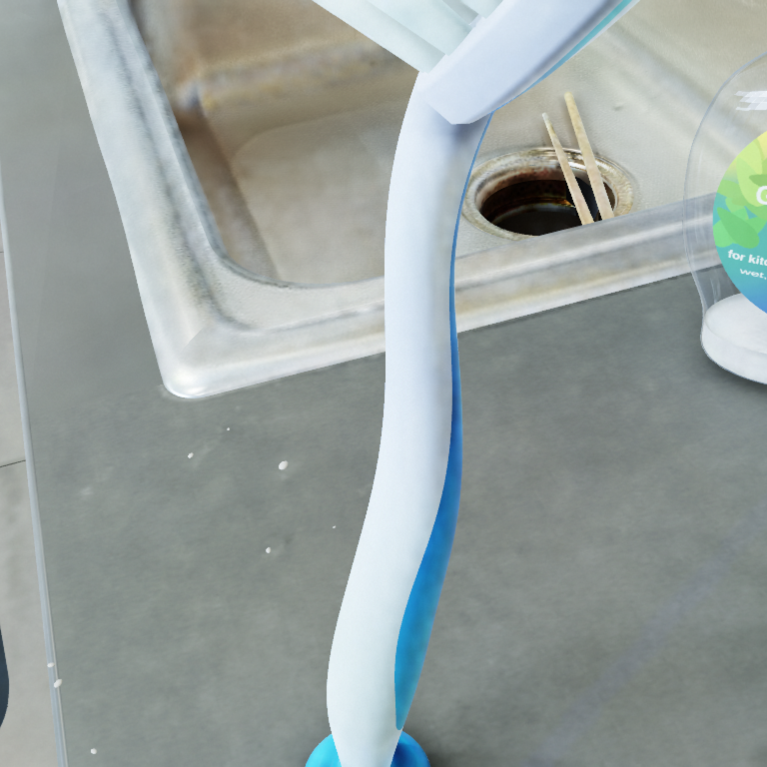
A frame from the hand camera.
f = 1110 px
Q1. Approach-axis distance from fingertips to the surface at x=526, y=34, please. I need it in inches.
A1. 0.8 in

Q2. Looking at the image, is the surface at x=526, y=34 situated on the gripper's left or right?
A2. right

Q3. Do I correct left or right to get aligned with the surface at x=139, y=327?
A3. left

Q4. To get the tool pointing straight at the surface at x=354, y=706, which way do I go and by how much (inches)?
A4. 0.2 in to the left, then 3.6 in down

Q5. please estimate depth for the surface at x=354, y=706
I need it in inches.
A5. 8.8 in

Q6. Estimate how much forward motion is left before the fingertips draw level with the surface at x=139, y=327. I need it in inches.
A6. 11.7 in

Q7. Given the wrist camera frame, should the end effector be moved up or down to point directly at the surface at x=526, y=34?
A7. up

